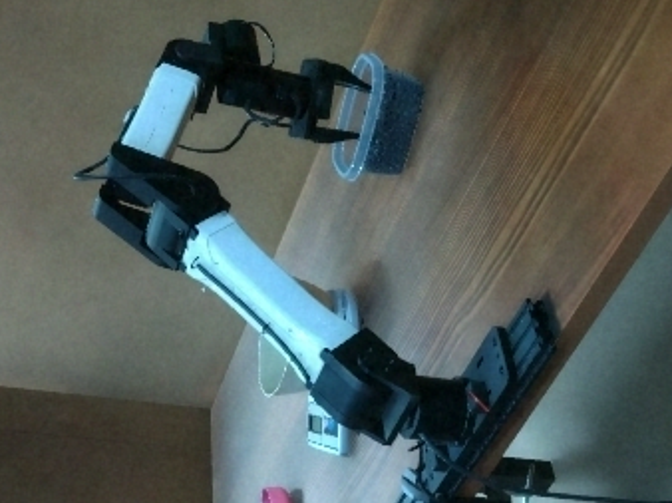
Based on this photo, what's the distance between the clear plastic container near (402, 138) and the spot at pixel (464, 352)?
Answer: 35 cm
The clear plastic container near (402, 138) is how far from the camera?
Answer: 148 cm
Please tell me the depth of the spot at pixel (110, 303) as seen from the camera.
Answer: 215 cm
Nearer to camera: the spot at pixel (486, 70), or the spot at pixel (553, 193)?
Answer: The spot at pixel (553, 193)
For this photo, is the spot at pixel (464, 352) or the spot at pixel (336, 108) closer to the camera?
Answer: The spot at pixel (464, 352)
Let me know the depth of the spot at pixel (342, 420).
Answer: 114 cm
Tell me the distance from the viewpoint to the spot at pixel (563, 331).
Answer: 105 cm
